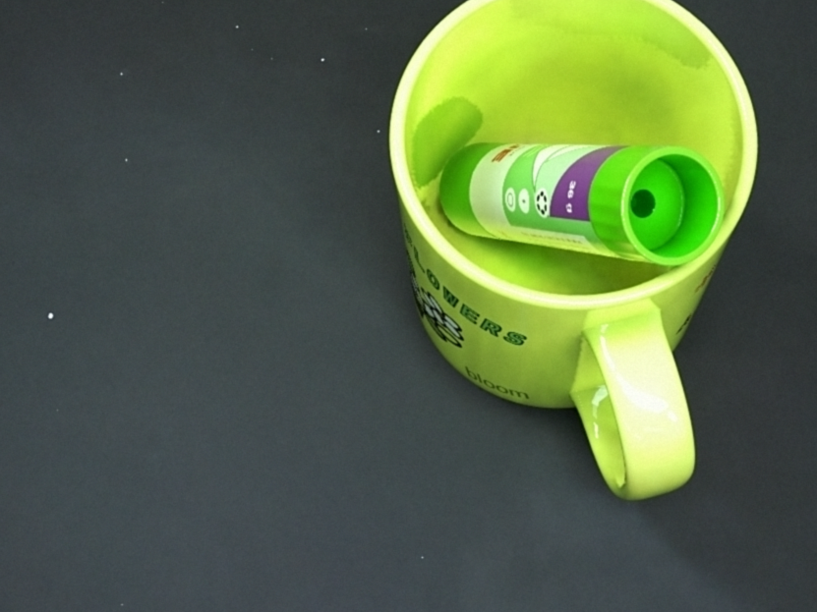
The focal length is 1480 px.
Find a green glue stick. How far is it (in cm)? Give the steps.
Position in the image: (638, 185)
Edge pixels: (596, 254), (598, 145)
Size in pixels = √((598 - 596)² + (254 - 145)²) = 109 px
Real size ≈ 2.6 cm
Depth = focal length · real size / size in pixels = 1480 · 2.6 / 109 = 35.3 cm
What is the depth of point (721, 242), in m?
0.334
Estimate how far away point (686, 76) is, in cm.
37.1
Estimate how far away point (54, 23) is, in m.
0.458
